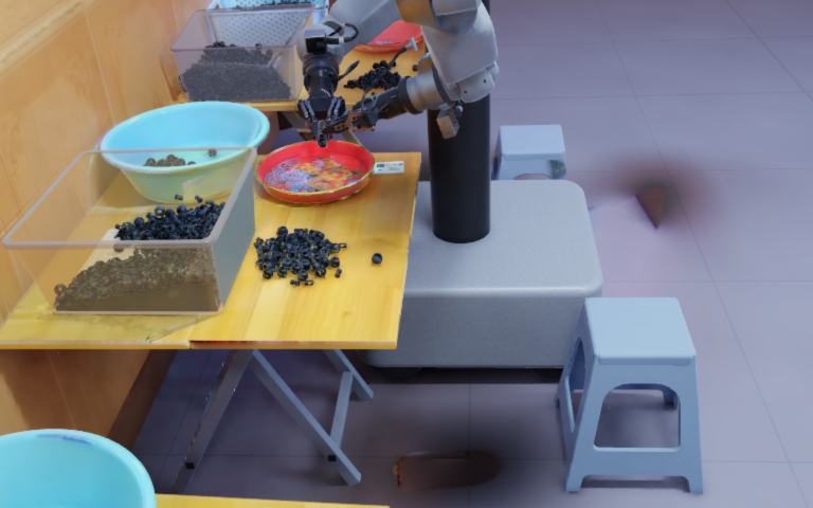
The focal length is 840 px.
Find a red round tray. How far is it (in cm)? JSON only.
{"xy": [347, 170], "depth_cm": 160.7}
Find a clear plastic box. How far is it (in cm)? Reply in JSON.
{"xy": [197, 274], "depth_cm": 118.8}
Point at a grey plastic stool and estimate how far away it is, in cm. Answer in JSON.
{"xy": [541, 153], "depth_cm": 209.2}
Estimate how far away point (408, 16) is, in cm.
109.7
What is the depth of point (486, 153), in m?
1.737
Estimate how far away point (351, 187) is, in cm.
151.7
